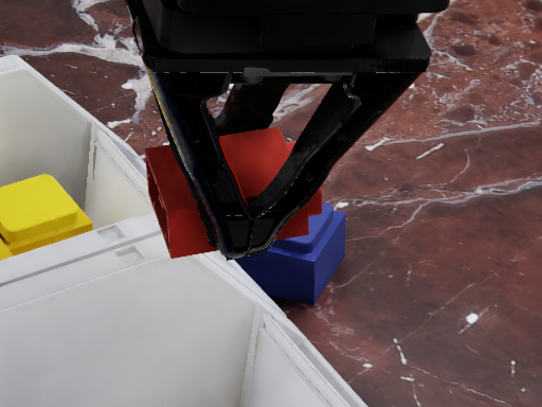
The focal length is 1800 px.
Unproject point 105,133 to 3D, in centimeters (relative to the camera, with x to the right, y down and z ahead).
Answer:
(-5.9, -2.5, 64.5)

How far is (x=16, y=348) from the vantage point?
516 mm

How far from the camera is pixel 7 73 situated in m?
0.615

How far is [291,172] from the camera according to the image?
0.466m

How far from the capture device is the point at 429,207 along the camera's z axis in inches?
26.98

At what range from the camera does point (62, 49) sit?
784 mm

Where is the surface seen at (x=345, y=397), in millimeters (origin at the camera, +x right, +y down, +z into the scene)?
(23, 59, 546)

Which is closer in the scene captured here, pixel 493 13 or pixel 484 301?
pixel 484 301

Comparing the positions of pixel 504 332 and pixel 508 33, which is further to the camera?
pixel 508 33

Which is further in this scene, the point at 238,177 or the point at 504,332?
the point at 504,332

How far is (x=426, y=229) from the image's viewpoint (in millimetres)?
673

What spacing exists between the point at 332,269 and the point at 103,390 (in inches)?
5.19

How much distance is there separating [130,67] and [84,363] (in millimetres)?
261

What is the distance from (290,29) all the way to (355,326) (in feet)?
0.758

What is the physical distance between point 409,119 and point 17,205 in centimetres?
19.5

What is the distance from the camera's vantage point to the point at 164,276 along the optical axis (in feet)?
1.744

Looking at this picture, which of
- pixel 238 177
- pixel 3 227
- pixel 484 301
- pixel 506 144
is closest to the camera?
pixel 238 177

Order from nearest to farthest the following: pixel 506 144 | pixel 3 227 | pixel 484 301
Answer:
1. pixel 3 227
2. pixel 484 301
3. pixel 506 144

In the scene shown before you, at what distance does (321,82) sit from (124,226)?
0.370 ft

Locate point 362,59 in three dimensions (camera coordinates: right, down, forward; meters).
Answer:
(0.022, -0.034, 0.431)

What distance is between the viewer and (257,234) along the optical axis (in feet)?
1.570

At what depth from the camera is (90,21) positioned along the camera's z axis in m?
0.804

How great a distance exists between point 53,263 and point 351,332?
0.139m
